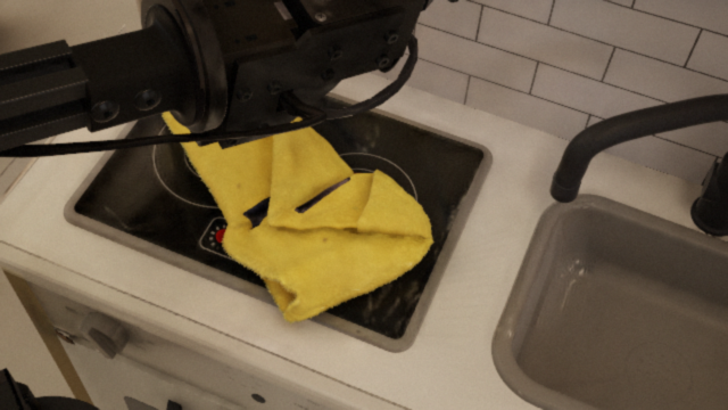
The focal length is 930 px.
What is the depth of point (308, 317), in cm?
63.4
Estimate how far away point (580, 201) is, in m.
0.711
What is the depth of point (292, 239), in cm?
66.1
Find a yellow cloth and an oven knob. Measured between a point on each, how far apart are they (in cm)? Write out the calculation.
Yellow cloth: at (289, 186), depth: about 67.6 cm
Oven knob: at (105, 342), depth: about 68.2 cm
Offset in the image plane: about 17.8 cm
Depth offset = 68.2 - 67.6 = 0.6 cm
Distance = sqrt(offset in the image plane^2 + depth offset^2) = sqrt(17.8^2 + 0.6^2) = 17.8 cm
